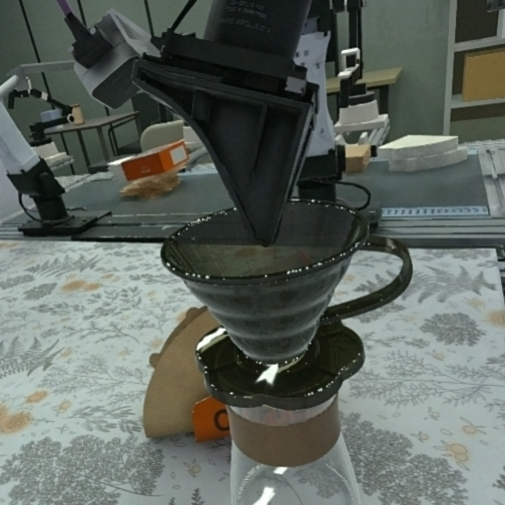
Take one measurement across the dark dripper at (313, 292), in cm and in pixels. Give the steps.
Physical size ≈ 9.6 cm
Opposite edges: (220, 324), (411, 259)
Size in the image = √((411 − 220)² + (324 − 259)²) = 202 px
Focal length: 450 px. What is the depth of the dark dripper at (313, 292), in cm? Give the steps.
Distance = focal length × physical size / size in the image = 450 × 9.6 / 202 = 21.4 cm
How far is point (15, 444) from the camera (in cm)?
44.0
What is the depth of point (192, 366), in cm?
38.8
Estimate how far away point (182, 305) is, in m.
0.633
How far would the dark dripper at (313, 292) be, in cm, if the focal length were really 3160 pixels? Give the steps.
Distance = focal length × physical size / size in the image = 3160 × 9.6 / 202 = 150.2 cm
